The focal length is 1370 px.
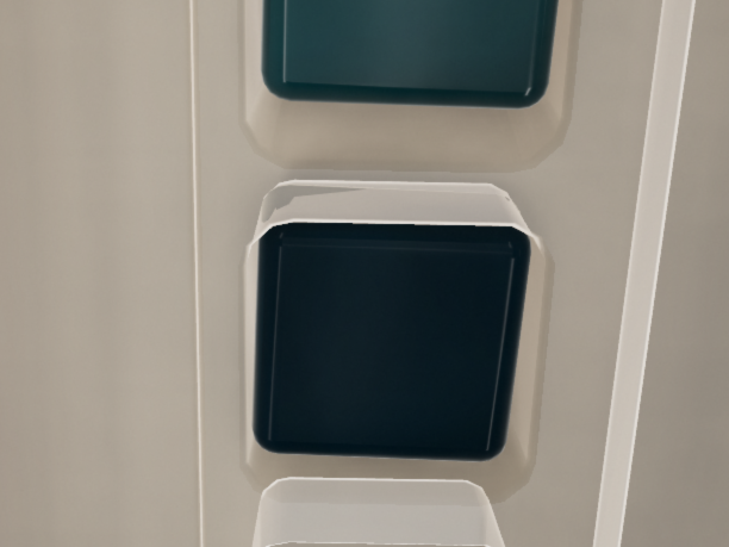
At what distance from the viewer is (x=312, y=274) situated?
101mm

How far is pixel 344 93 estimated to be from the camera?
9.6 centimetres

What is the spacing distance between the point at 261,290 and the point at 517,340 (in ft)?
0.065

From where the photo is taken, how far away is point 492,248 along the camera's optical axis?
0.101 meters

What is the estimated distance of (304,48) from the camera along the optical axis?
0.094 m

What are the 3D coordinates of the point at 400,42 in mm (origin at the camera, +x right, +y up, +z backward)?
(2, 16, -94)

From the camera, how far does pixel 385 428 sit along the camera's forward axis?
0.349 ft

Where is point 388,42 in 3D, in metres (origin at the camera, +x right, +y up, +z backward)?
(0.002, 0.016, -0.094)

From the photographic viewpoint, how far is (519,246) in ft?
0.332

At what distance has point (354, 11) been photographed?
9.3 centimetres

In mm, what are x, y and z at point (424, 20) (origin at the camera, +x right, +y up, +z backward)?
(4, 17, -94)

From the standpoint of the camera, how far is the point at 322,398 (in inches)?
4.14

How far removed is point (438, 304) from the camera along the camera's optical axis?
0.336 feet

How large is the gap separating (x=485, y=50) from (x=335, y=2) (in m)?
0.011
